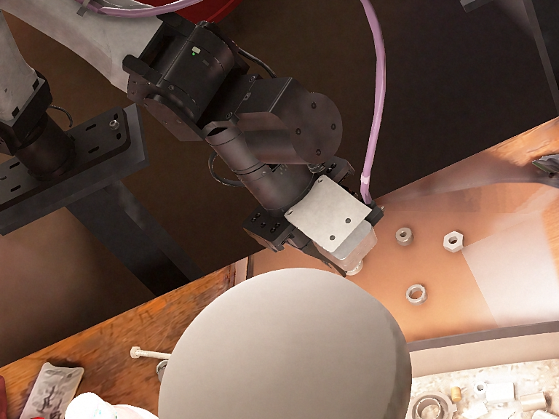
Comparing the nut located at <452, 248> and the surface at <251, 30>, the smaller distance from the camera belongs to the nut located at <452, 248>.
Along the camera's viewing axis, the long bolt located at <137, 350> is 101.9 cm out.
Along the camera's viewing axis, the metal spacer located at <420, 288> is 92.6 cm out.
